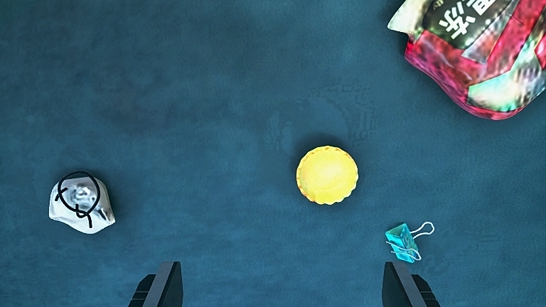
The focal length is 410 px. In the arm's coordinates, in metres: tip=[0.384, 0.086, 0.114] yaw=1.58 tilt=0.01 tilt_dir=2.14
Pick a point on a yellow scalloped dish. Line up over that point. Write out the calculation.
Yellow scalloped dish: pixel (328, 182)
Where the gripper would land: (276, 155)
Offset right in the picture ≈ 0.041 m
Offset up in the picture ≈ -0.022 m
Picture right, in the arm's axes = (cos(yaw), sin(yaw)) = (cos(1.58), sin(1.58)) = (-0.009, 1.000)
Picture up, in the arm's axes = (-sin(yaw), cos(yaw)) = (-1.000, -0.009)
Move = offset right · picture right + offset up · picture up = 0.041 · (-0.009, 1.000) + (-0.022) · (-1.000, -0.009) = (0.022, 0.041) m
Goal = tip + move = (0.384, 0.086) + (0.022, 0.041) = (0.406, 0.127) m
Length of the move = √(0.022² + 0.041²) = 0.047 m
Lined up before the move (within 0.02 m)? 0.047 ≥ 0.02, so no
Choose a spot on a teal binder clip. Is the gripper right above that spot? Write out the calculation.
Teal binder clip: pixel (399, 237)
Where the gripper would land: (276, 155)
Offset right in the picture ≈ 0.098 m
Offset up in the picture ≈ -0.065 m
Picture right, in the arm's axes = (cos(yaw), sin(yaw)) = (cos(1.58), sin(1.58)) = (-0.009, 1.000)
Picture up, in the arm's axes = (-sin(yaw), cos(yaw)) = (-1.000, -0.009)
Move = offset right · picture right + offset up · picture up = 0.098 · (-0.009, 1.000) + (-0.065) · (-1.000, -0.009) = (0.064, 0.099) m
Goal = tip + move = (0.384, 0.086) + (0.064, 0.099) = (0.448, 0.185) m
Length of the move = √(0.064² + 0.099²) = 0.118 m
Lined up (within 0.02 m)? 0.118 ≥ 0.02, so no
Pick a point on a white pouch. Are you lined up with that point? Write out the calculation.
White pouch: pixel (75, 196)
Where the gripper would land: (276, 155)
Offset right in the picture ≈ -0.147 m
Offset up in the picture ≈ -0.023 m
Picture right, in the arm's axes = (cos(yaw), sin(yaw)) = (cos(1.58), sin(1.58)) = (-0.009, 1.000)
Picture up, in the arm's axes = (-sin(yaw), cos(yaw)) = (-1.000, -0.009)
Move = offset right · picture right + offset up · picture up = -0.147 · (-0.009, 1.000) + (-0.023) · (-1.000, -0.009) = (0.024, -0.147) m
Goal = tip + move = (0.384, 0.086) + (0.024, -0.147) = (0.408, -0.061) m
Length of the move = √(0.024² + (-0.147)²) = 0.149 m
Lined up (within 0.02 m)? 0.149 ≥ 0.02, so no
